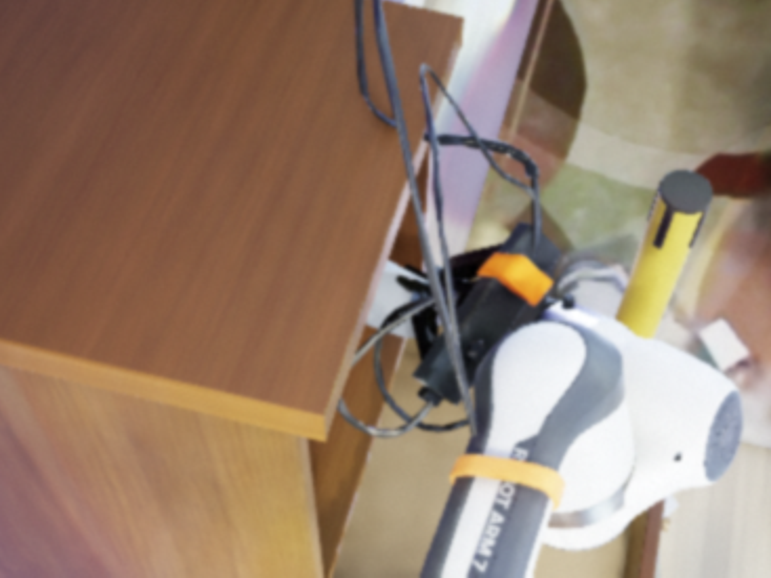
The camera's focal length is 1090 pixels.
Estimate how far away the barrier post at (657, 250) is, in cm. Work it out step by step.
Physical size ~ 6.5 cm
Edges: (641, 244), (684, 261)
Apparent size = sqrt((684 - 641)**2 + (261 - 244)**2) = 46 px
Depth = focal length * physical size / apparent size = 1090 * 6.5 / 46 = 154.0 cm
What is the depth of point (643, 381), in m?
0.792
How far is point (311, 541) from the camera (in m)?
0.852
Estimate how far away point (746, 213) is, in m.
2.731
